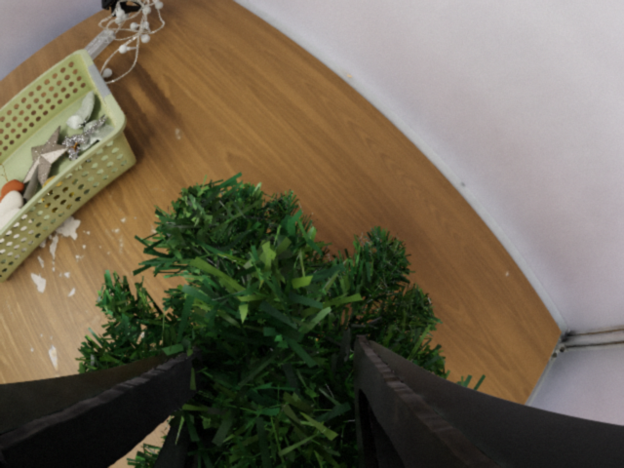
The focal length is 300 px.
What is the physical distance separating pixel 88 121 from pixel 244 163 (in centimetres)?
26.1

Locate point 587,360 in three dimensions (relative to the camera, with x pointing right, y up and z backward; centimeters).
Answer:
(48.5, -22.2, -33.9)

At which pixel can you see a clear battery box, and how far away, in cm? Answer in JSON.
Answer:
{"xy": [92, 49], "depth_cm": 36.4}

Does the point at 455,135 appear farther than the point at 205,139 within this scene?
Yes

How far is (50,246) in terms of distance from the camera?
286 mm

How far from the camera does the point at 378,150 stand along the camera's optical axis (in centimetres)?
40.8

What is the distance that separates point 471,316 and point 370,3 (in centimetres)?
45.7

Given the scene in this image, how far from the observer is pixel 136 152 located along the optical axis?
1.128ft

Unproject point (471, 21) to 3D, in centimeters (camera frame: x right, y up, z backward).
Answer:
(18.4, 24.5, -25.4)

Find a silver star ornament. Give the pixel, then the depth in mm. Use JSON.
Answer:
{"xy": [50, 149], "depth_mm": 299}

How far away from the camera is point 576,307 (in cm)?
36.8

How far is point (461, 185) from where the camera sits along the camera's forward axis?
43.8cm

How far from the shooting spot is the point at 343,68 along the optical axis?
0.47 m

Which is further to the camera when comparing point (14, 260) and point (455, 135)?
point (455, 135)

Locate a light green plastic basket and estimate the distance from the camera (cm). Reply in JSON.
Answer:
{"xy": [115, 145], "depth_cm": 27.8}

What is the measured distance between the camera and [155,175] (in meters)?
0.34

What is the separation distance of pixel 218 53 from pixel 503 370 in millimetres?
661

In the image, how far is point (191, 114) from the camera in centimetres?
37.4

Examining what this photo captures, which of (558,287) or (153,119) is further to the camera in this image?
(558,287)

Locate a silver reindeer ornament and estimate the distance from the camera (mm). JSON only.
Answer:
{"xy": [76, 140], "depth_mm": 312}

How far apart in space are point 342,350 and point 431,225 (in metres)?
0.33
